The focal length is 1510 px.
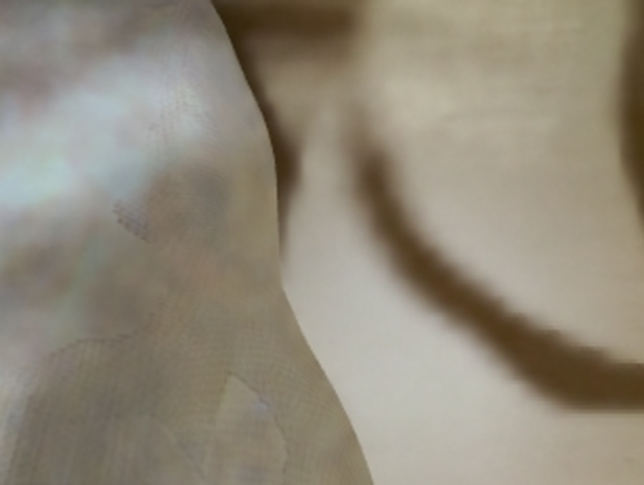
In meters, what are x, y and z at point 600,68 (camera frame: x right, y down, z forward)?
(0.086, -0.054, 0.469)

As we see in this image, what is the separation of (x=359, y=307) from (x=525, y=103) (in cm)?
9.4

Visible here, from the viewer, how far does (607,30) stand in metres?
0.463

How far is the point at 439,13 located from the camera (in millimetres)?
463

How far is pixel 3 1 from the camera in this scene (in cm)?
41.9

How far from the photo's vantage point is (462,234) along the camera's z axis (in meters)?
0.502

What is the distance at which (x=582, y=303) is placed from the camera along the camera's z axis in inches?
20.23

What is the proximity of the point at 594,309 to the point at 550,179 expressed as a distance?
53 millimetres

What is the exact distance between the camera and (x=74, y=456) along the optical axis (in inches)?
11.66

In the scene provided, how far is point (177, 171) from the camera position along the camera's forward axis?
14.75 inches

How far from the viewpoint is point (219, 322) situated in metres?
0.335

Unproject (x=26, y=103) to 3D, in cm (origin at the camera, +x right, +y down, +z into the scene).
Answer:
(-7.6, -3.6, 38.8)

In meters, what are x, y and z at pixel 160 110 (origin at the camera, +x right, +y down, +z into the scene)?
(-0.042, -0.034, 0.389)

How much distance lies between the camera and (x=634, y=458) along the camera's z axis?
54.7 cm

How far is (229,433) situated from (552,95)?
0.668 feet
